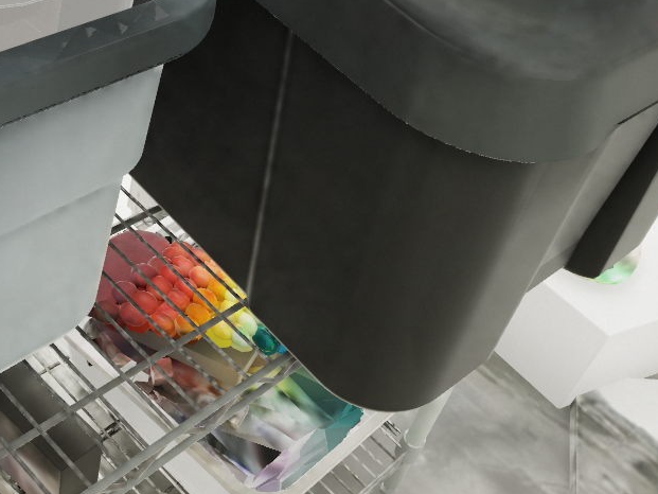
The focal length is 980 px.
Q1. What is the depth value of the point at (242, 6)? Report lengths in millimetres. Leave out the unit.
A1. 535

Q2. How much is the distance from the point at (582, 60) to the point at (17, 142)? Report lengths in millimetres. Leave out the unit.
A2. 250

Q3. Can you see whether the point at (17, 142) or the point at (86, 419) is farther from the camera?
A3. point at (86, 419)

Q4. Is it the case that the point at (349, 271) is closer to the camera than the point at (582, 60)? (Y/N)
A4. N

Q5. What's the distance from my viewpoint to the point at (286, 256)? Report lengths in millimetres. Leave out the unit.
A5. 593

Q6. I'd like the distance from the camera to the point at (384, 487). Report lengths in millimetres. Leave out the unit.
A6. 1384

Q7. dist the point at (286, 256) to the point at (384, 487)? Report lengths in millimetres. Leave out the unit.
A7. 864

